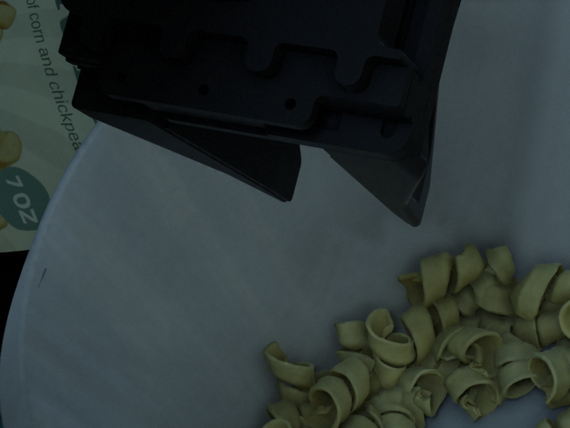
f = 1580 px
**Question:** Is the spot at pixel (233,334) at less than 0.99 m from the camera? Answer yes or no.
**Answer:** Yes

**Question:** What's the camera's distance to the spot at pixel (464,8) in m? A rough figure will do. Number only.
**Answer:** 0.59

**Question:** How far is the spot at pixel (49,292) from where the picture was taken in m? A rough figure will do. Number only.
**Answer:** 0.51

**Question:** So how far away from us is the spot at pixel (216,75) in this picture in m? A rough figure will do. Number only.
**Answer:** 0.33

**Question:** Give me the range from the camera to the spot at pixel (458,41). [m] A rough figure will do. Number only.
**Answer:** 0.59

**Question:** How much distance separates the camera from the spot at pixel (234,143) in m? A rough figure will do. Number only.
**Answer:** 0.39

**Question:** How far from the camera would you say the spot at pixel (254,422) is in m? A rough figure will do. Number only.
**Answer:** 0.59

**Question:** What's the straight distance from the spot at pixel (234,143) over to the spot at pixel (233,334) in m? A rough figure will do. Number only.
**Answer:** 0.22

